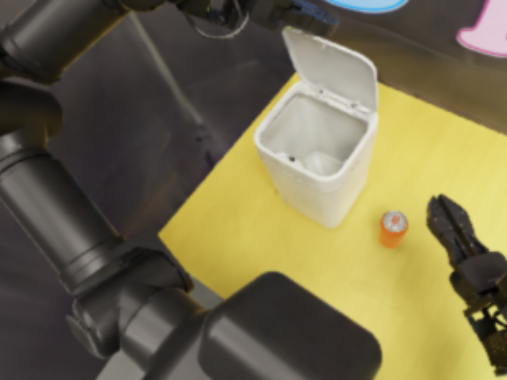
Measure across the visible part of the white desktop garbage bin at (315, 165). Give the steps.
True size: about 24.1 cm
Opposite edges: (266, 115), (373, 145)
Apparent size = sqrt((373 - 266)^2 + (145 - 115)^2) = 111 px
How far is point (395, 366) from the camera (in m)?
0.844
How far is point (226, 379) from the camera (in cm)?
31.6
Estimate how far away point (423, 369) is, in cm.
83.6
